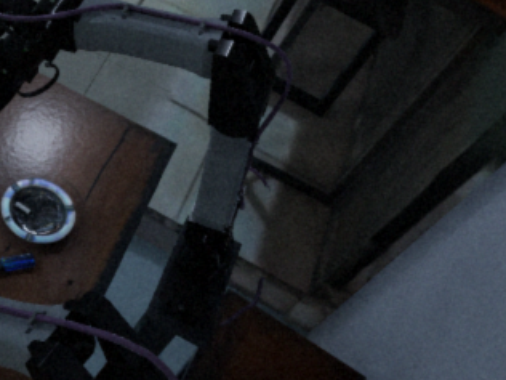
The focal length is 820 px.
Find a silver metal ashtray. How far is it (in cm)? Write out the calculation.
Location: (56, 212)
Edges: (2, 210), (75, 210)
Apparent size = 75 − 2 = 73 px
Physical size ≈ 11.7 cm
Distance from the camera = focal length × physical size ÷ apparent size = 820 × 11.7 ÷ 73 = 131.4 cm
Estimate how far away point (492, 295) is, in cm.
140.4
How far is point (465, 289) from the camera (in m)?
1.509
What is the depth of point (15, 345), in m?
0.716
